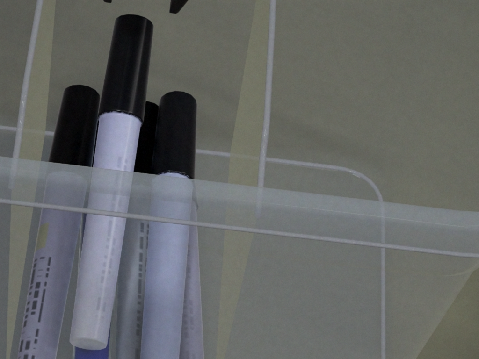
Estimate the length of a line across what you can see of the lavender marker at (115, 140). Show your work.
Actual span ≈ 1.6 cm
Edges: (96, 138), (137, 143)
Apparent span = √((137 - 96)² + (143 - 138)²) = 41 px
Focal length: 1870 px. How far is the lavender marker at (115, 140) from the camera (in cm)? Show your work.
Depth = focal length × actual span / apparent span = 1870 × 1.6 / 41 = 73.0 cm
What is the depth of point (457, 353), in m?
0.76
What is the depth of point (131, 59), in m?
0.74
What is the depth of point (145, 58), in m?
0.75
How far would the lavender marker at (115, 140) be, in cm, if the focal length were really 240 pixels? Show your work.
Depth = focal length × actual span / apparent span = 240 × 1.6 / 41 = 9.4 cm
